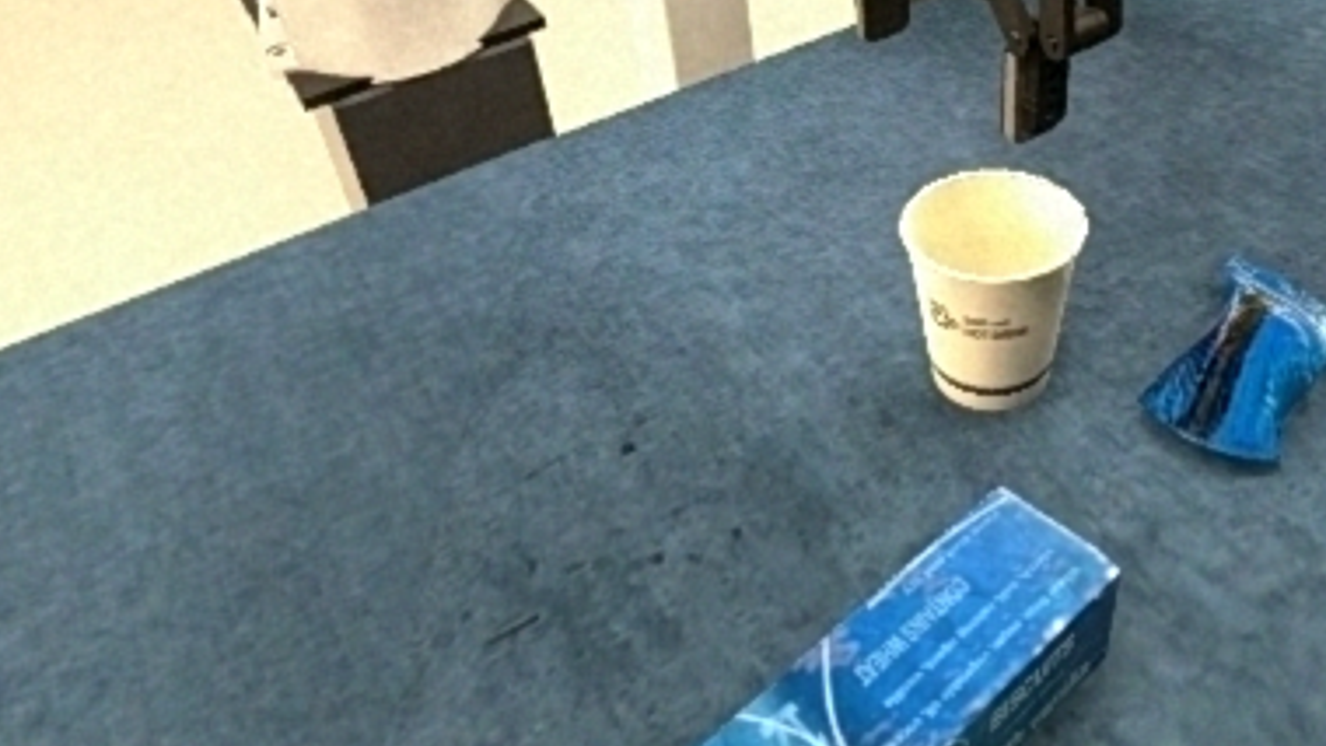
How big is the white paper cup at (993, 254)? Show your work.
Physical span ≈ 10.4 cm
Edge pixels: (993, 171), (993, 408)
Span in pixels = 408 − 171 = 237 px
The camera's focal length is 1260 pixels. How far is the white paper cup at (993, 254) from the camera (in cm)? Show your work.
Distance from the camera = focal length × physical span ÷ span in pixels = 1260 × 10.4 ÷ 237 = 55.3 cm
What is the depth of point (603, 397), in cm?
58.2
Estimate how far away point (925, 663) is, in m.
0.403
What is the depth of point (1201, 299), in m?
0.600
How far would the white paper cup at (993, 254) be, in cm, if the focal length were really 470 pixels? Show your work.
Distance from the camera = focal length × physical span ÷ span in pixels = 470 × 10.4 ÷ 237 = 20.6 cm
